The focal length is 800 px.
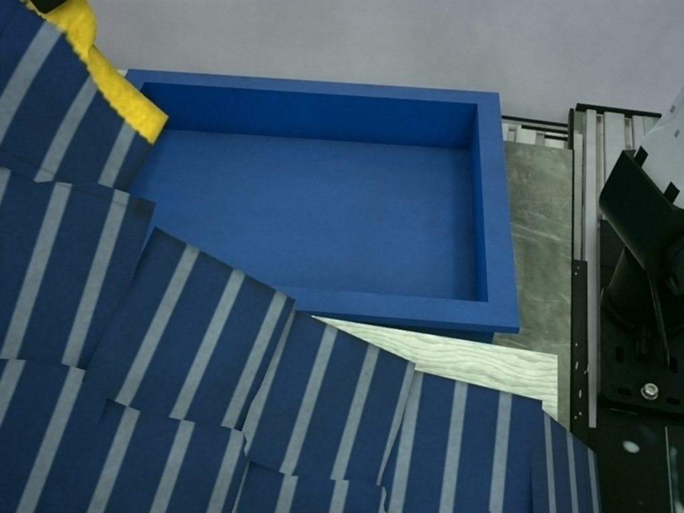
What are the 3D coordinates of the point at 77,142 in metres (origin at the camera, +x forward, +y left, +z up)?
(0.358, 0.119, 0.051)

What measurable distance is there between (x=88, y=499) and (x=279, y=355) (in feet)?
0.373

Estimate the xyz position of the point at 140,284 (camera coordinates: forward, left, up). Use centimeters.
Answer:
(37.6, 9.5, -1.3)

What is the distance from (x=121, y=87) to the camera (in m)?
0.369

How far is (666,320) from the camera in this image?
2.022 feet

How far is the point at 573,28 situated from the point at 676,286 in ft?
1.169

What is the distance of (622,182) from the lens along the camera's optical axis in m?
0.566

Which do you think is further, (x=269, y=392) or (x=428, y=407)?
(x=428, y=407)

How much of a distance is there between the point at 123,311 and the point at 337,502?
14.2 centimetres

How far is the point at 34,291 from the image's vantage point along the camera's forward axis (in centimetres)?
35.2

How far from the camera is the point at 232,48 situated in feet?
3.003

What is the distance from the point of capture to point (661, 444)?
0.578 metres

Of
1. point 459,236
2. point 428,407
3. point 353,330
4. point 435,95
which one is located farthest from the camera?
point 435,95

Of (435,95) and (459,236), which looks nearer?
(459,236)

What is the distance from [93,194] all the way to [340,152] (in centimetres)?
46.5

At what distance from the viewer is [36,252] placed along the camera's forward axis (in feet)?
1.155

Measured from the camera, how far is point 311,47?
89.4 centimetres

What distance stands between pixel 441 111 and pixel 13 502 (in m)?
0.559

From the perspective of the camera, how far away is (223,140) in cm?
81.7

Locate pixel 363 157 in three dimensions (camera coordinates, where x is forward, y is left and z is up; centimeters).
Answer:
(80.2, -2.2, 10.0)

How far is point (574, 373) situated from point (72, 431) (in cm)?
40.1

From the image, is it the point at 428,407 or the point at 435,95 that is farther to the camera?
the point at 435,95

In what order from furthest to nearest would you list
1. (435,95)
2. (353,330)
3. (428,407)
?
(435,95), (353,330), (428,407)
